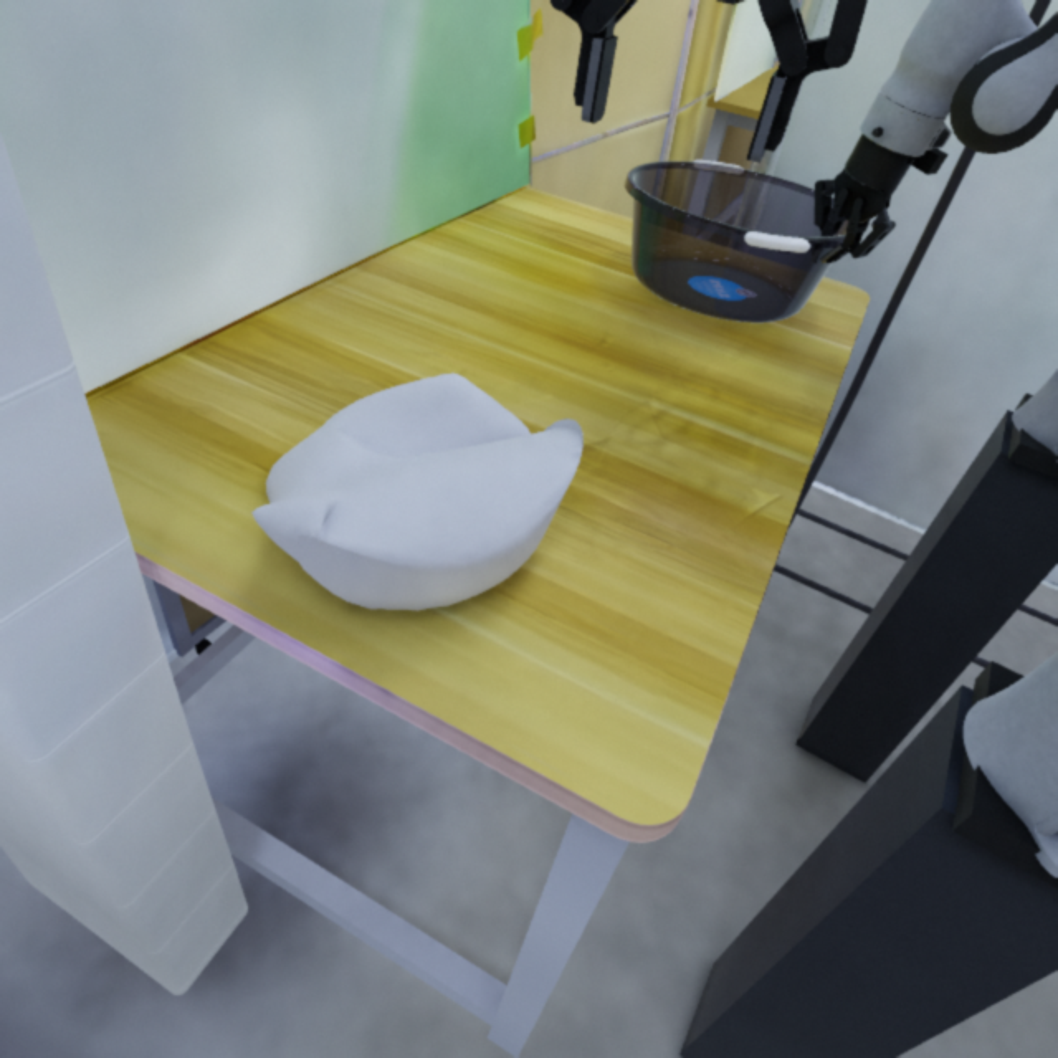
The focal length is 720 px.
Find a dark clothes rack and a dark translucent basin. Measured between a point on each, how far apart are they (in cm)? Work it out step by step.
Dark clothes rack: pixel (898, 293), depth ~ 128.8 cm
Dark translucent basin: pixel (772, 242), depth ~ 97.1 cm
Difference across the image ~ 33.5 cm
Depth difference = 128.8 - 97.1 = 31.7 cm
Straight-line distance = sqrt(difference across the image**2 + depth difference**2) = sqrt(33.5**2 + 31.7**2) = 46.1 cm
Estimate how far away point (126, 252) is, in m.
0.767
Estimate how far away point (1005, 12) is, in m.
0.793
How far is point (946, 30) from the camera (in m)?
0.809
